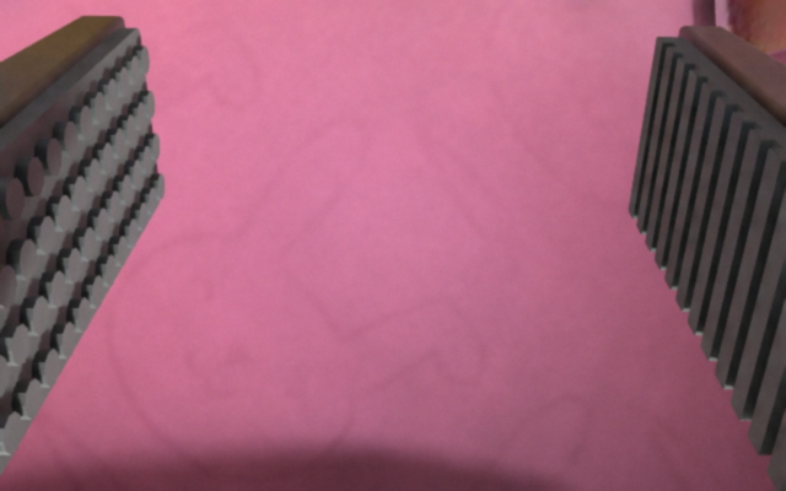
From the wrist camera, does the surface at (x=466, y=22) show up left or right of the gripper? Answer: For the surface at (x=466, y=22), it's right.
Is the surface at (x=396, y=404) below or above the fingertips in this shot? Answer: In the shot, the surface at (x=396, y=404) is below the fingertips.
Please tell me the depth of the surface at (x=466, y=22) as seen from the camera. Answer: 23.3 centimeters.
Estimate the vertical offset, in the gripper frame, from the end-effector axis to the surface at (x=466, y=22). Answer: Go 2.2 centimeters down.
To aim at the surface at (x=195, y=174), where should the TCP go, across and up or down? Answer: You'd go 5.6 centimeters left and 5.9 centimeters down.
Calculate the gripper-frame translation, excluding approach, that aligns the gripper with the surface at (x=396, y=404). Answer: Shift 0.1 centimeters left and 11.3 centimeters down.
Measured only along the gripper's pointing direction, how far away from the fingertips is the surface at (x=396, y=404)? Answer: 8.5 centimeters in the pointing direction.
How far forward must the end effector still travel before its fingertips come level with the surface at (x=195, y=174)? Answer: 11.5 centimeters in the pointing direction.
